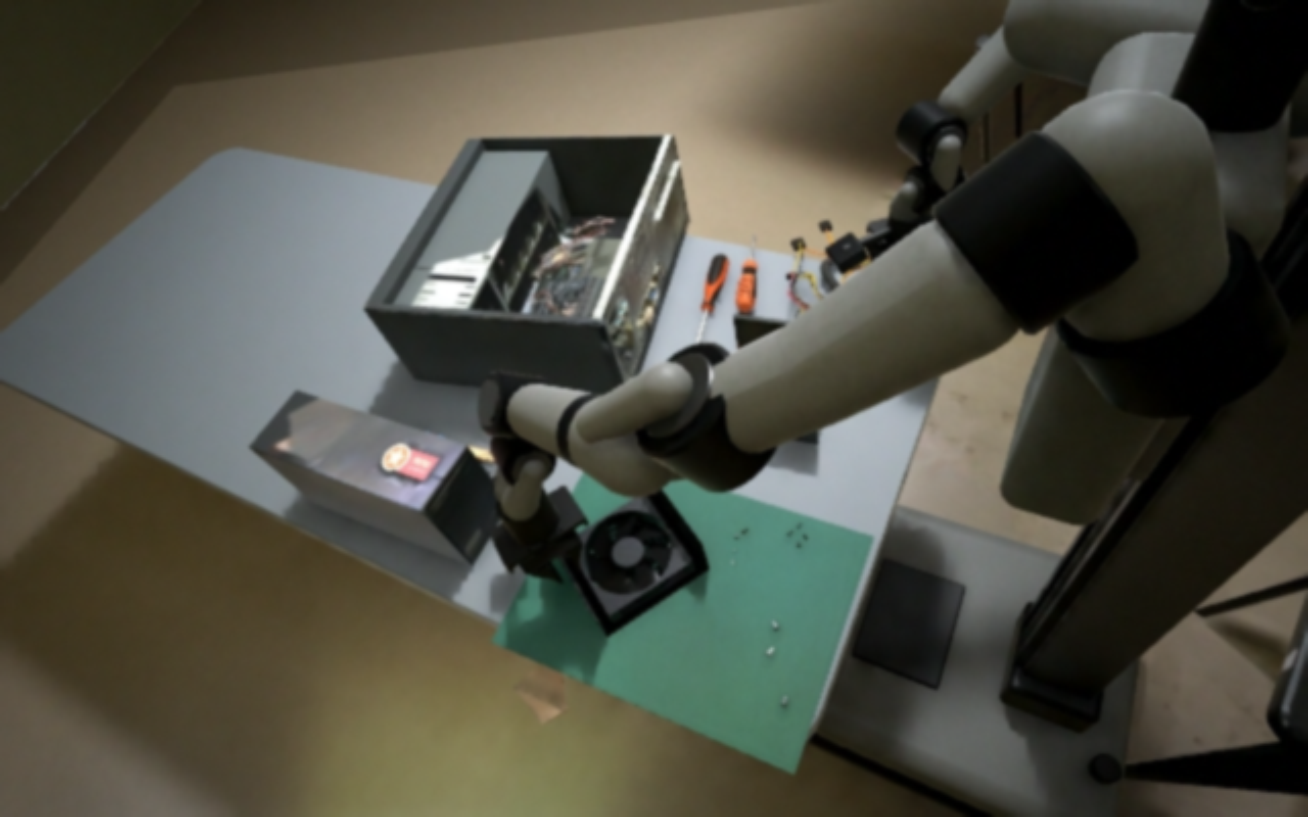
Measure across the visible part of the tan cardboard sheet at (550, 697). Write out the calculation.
True size ~ 6.6 cm
Endpoints: (530, 672), (562, 712)
Size in the image = sqrt((562 - 530)**2 + (712 - 672)**2) = 51 px
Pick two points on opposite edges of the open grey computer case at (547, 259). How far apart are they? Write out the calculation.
True size ~ 43.2 cm
Endpoints: (399, 250), (674, 267)
Size in the image = sqrt((674 - 399)**2 + (267 - 250)**2) = 276 px
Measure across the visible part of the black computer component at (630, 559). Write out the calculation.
True size ~ 16.4 cm
Endpoints: (579, 594), (686, 523)
Size in the image = sqrt((686 - 579)**2 + (594 - 523)**2) = 128 px
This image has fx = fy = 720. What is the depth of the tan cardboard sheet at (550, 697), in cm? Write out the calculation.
Distance = focal length * true size / size in the image = 720 * 6.6 / 51 = 93.2 cm
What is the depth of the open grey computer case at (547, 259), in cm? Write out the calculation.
Distance = focal length * true size / size in the image = 720 * 43.2 / 276 = 112.7 cm
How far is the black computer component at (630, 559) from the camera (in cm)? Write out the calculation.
Distance = focal length * true size / size in the image = 720 * 16.4 / 128 = 92.2 cm
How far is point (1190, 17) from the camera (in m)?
0.53
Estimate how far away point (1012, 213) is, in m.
0.35
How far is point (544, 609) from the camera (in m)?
0.91
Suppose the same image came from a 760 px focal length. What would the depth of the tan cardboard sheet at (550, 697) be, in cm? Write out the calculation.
Distance = focal length * true size / size in the image = 760 * 6.6 / 51 = 98.4 cm
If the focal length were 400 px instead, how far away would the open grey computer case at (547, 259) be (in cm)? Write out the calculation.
Distance = focal length * true size / size in the image = 400 * 43.2 / 276 = 62.6 cm
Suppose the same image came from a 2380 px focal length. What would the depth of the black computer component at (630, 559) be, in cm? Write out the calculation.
Distance = focal length * true size / size in the image = 2380 * 16.4 / 128 = 304.9 cm
